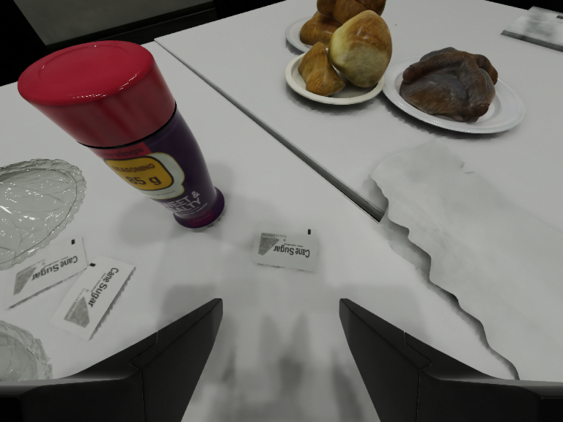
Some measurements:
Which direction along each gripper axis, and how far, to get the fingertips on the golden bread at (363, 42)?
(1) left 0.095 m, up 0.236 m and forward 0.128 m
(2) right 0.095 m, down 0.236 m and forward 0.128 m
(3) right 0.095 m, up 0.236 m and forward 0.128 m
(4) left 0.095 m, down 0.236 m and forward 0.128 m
(3) right 0.095 m, up 0.236 m and forward 0.128 m
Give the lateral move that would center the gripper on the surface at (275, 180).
left 0.006 m
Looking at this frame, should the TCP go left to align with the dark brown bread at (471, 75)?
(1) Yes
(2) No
(2) No
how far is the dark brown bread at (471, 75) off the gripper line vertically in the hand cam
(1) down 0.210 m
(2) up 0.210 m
(2) up 0.210 m
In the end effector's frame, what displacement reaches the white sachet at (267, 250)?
left 0.011 m, up 0.014 m and forward 0.059 m
